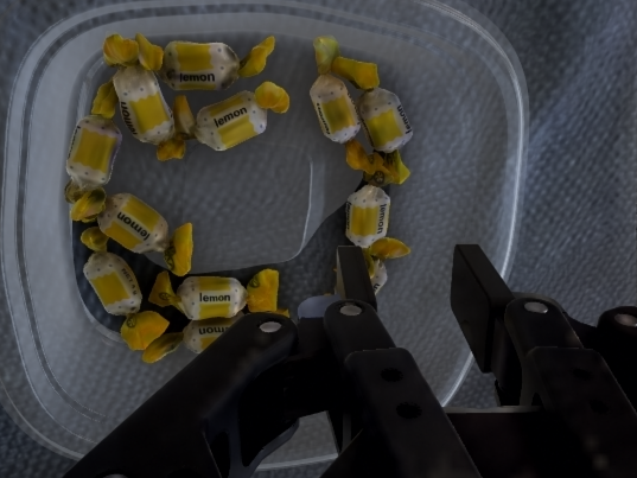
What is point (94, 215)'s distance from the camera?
7.77 inches

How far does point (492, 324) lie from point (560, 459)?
5.0cm

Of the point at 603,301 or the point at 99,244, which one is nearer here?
the point at 99,244

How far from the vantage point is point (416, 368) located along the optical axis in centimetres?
9.8

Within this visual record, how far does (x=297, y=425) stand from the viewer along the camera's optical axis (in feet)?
0.410

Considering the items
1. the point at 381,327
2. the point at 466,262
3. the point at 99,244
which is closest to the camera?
the point at 381,327

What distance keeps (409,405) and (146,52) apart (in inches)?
5.56

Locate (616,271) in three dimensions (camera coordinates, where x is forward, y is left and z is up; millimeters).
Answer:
(284, -151, -16)

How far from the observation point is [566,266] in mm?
276

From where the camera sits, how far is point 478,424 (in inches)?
3.70

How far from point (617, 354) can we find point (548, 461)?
0.143ft

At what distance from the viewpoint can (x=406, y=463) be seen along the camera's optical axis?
7.7cm

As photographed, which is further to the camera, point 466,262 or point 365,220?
point 365,220

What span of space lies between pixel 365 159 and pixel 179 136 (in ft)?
0.231

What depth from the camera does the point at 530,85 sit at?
0.230 metres

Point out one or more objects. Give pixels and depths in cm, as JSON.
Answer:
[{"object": "sweet", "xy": [121, 212], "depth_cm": 20.1}]

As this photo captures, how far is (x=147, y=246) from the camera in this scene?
0.208 m

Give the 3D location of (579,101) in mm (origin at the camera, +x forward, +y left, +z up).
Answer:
(236, -110, 58)
